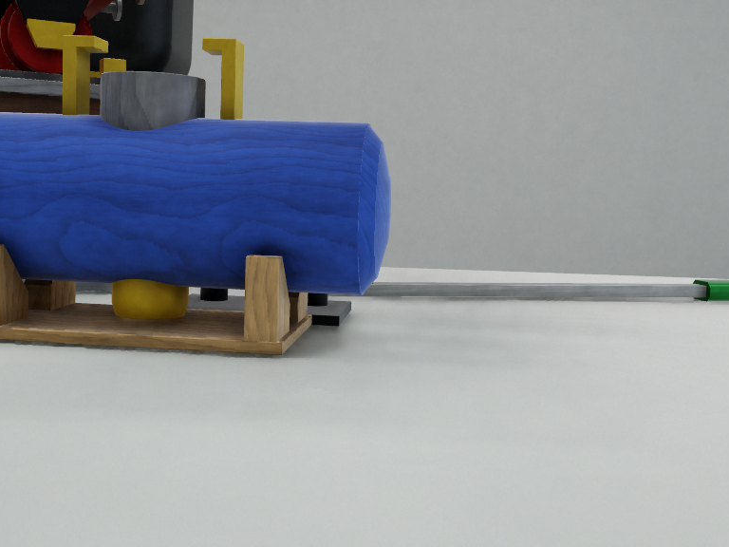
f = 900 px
the long thin bar at [521, 290] observed depth - 52.2 cm.
3D dist the long thin bar at [521, 290] to the cradle at [221, 313] - 20.7 cm.
sensor-to-tank at [55, 208] distance - 32.4 cm.
